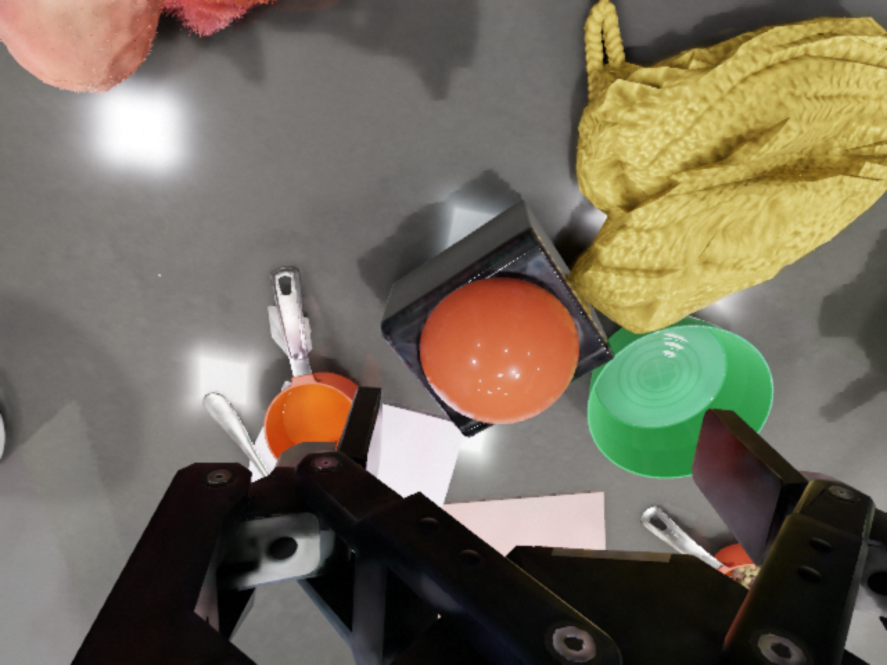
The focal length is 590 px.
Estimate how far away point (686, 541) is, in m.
0.479
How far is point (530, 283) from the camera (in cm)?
31.7
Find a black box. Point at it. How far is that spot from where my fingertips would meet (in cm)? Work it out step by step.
Where the fingertips would meet: pixel (533, 409), depth ≈ 17.2 cm
Black box: pixel (492, 309), depth ≈ 30.5 cm
Forward = object depth - fingertip depth = 30.5 - 17.2 = 13.3 cm
Right of the fingertips ≈ -0.1 cm
Down from the fingertips ≈ -3.4 cm
Total distance = sqrt(forward^2 + right^2 + down^2) = sqrt(13.3^2 + (-0.1)^2 + (-3.4)^2) = 13.7 cm
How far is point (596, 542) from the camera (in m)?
0.505
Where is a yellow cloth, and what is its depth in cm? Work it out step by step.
Position in the image: (682, 143)
Opposite edges: (703, 43), (759, 286)
Size in the image = sqrt((759 - 703)^2 + (286 - 43)^2) = 249 px
Actual size ≈ 13.4 cm
Distance from the camera = focal length * actual size / size in the image = 590 * 13.4 / 249 = 31.8 cm
